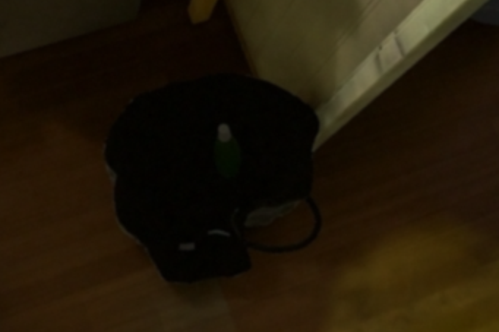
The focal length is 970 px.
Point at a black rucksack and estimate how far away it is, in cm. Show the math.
Location: (199, 164)
Edges: (112, 197), (312, 157)
Apparent span = sqrt((312 - 112)^2 + (197 - 157)^2) = 204 px
Real span ≈ 45.2 cm
Distance = focal length * real span / apparent span = 970 * 45.2 / 204 = 214.9 cm
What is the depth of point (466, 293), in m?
2.476
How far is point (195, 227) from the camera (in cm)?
226.9
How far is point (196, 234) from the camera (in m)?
2.274
